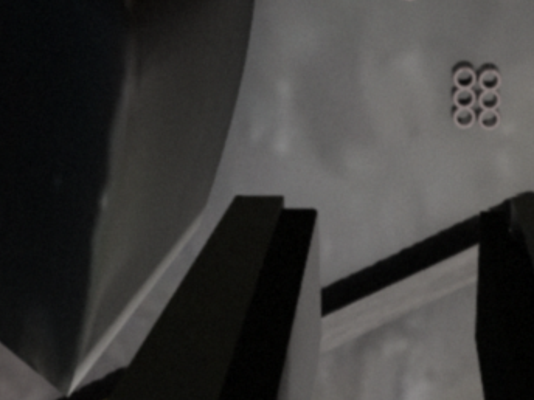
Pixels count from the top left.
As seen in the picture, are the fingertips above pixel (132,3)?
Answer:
nope
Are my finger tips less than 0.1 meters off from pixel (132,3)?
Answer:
yep
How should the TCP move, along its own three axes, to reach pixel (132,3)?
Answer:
left 0.029 meters, up 0.018 meters and forward 0.030 meters
